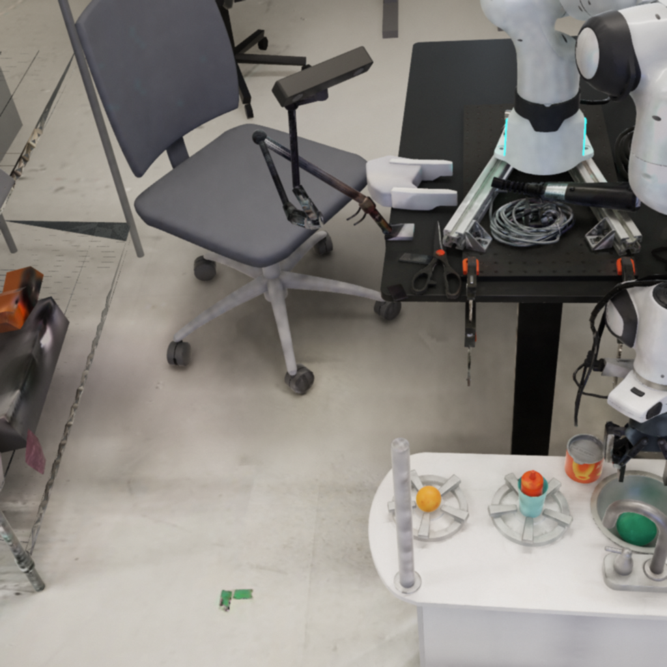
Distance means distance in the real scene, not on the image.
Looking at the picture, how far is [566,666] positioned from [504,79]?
1309mm

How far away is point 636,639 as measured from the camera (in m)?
1.40

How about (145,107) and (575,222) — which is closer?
(575,222)

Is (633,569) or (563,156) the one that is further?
(563,156)

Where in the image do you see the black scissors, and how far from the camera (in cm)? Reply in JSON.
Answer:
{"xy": [439, 250], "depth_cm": 159.5}

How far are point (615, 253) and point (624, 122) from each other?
1.555ft

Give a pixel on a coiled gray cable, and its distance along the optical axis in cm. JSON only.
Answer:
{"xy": [516, 237], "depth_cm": 157.6}

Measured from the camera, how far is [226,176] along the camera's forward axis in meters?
2.27

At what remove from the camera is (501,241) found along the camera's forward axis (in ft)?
5.20

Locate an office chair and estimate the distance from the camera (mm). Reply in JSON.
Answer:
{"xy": [173, 83], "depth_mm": 2228}

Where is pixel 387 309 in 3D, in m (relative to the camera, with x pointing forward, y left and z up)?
(2.471, -0.155, 0.068)

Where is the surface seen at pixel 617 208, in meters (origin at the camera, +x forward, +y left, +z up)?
(1.541, -0.504, 0.221)

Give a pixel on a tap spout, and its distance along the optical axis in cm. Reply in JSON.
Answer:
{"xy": [642, 508], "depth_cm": 127.6}

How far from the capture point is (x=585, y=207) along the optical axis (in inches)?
64.90

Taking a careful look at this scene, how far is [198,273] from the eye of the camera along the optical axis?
106.10 inches

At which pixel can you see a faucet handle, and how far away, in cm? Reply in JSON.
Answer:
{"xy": [625, 553], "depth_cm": 133.4}

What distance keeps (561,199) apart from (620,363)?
356 millimetres

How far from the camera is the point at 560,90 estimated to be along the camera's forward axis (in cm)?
153.6

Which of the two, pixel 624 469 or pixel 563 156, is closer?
pixel 624 469

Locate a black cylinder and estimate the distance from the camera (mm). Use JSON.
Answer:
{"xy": [593, 196], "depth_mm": 1551}

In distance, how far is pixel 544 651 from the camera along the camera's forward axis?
1.46 metres

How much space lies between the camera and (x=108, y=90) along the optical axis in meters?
2.03

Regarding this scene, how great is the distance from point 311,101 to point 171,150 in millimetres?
1039
